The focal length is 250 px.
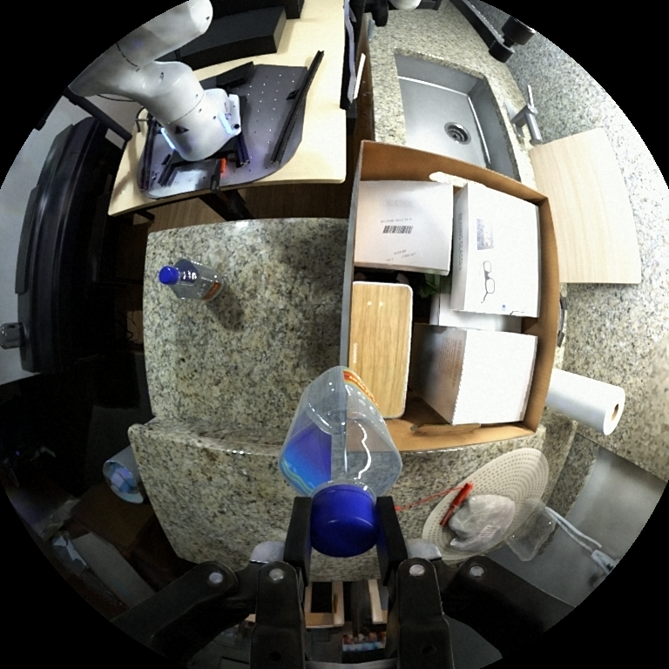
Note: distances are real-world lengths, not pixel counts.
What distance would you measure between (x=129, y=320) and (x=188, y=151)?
157.2 cm

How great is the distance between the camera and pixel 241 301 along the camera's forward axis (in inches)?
20.32

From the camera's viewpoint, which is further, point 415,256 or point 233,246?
point 233,246

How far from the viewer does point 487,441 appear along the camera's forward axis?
0.949ft

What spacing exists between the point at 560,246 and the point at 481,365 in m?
0.548

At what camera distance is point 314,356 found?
20.94 inches

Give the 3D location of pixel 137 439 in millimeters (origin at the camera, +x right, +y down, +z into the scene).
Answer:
(-456, 243, 419)

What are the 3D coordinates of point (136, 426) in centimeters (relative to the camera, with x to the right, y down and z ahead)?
(-46.4, 21.5, 43.2)

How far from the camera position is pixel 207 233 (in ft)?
1.634

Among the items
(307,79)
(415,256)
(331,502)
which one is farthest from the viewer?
(307,79)

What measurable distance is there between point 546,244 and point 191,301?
71.7 cm

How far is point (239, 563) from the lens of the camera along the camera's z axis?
18.19 inches

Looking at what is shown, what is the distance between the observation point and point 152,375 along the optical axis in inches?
20.62

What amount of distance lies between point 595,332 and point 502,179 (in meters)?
0.554

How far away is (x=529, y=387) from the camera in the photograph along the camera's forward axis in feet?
1.043

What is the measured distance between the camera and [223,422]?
21.25 inches

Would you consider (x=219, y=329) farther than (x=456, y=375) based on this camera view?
Yes
